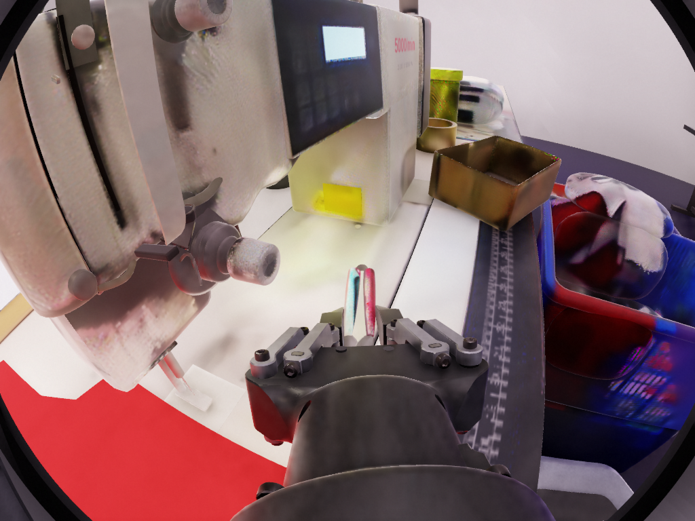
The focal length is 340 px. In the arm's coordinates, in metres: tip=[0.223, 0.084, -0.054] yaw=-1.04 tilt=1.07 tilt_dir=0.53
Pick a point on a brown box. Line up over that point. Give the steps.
Brown box: at (524, 171)
Where the gripper would land: (360, 332)
Offset right in the picture ~ 0.250 m
Offset up in the picture ~ 0.245 m
Picture right, in the arm's axes = (cos(yaw), sin(yaw)) = (cos(-1.04), sin(-1.04)) = (0.506, -0.862)
Picture up, in the arm's axes = (-sin(yaw), cos(yaw)) = (0.862, 0.506)
Move = offset right * picture right + offset up * picture up = 0.250 * (0.506, -0.862) + 0.245 * (0.862, 0.506) = (0.338, -0.092) m
Target = tip + move = (0.223, 0.084) + (0.338, -0.092) = (0.561, -0.008) m
Distance to move = sqrt(0.338**2 + (-0.092)**2) = 0.350 m
Lined up to begin with (within 0.02 m)? 0.350 >= 0.02, so no
